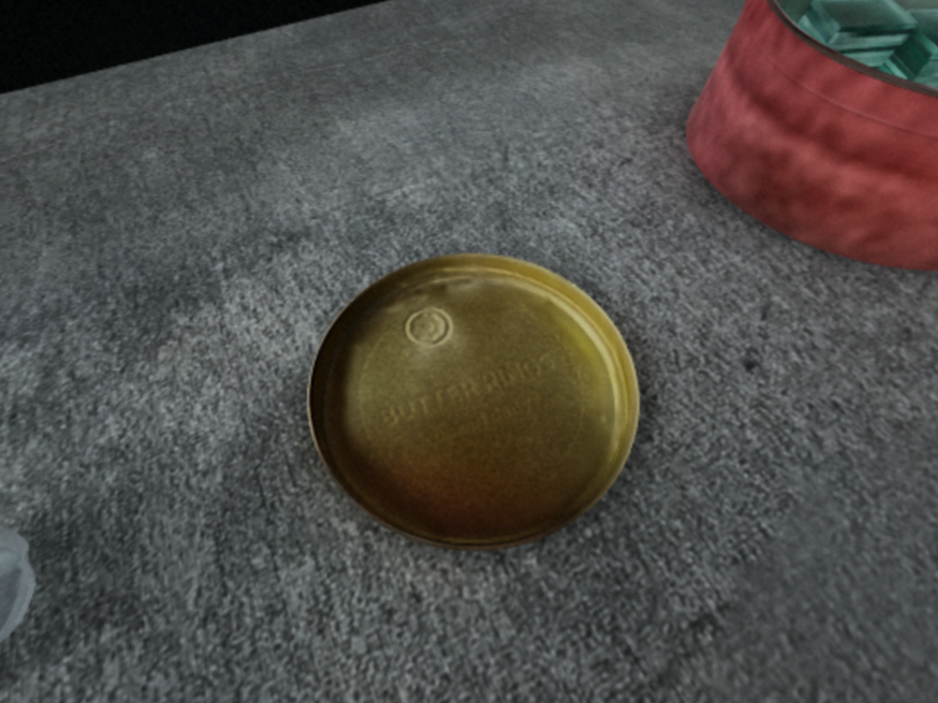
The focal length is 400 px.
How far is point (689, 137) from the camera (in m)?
0.288
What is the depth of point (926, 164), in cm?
18.8
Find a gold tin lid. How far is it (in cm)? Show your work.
Pixel: (435, 385)
Endpoints: (307, 402), (639, 402)
Span in the image = 639 - 307 = 332 px
Actual span: about 15.7 cm
Distance from the camera = focal length * actual span / span in the image = 400 * 15.7 / 332 = 18.9 cm
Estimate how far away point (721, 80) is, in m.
0.256
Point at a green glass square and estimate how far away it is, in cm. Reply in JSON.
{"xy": [843, 15], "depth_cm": 27.1}
